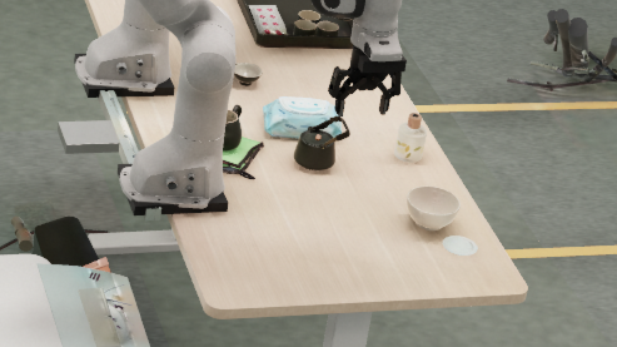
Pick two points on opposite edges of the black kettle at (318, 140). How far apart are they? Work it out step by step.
Physical span ≈ 8.6 cm
Edge pixels: (302, 131), (335, 149)
Span in pixels = √((335 − 302)² + (149 − 131)²) = 38 px
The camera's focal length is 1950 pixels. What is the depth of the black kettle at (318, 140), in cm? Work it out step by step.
Distance = focal length × physical span ÷ span in pixels = 1950 × 8.6 ÷ 38 = 441.3 cm
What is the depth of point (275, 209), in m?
4.188
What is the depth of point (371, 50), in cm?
379.7
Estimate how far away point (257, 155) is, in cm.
437.3
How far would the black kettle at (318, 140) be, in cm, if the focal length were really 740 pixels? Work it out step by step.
Distance = focal length × physical span ÷ span in pixels = 740 × 8.6 ÷ 38 = 167.5 cm
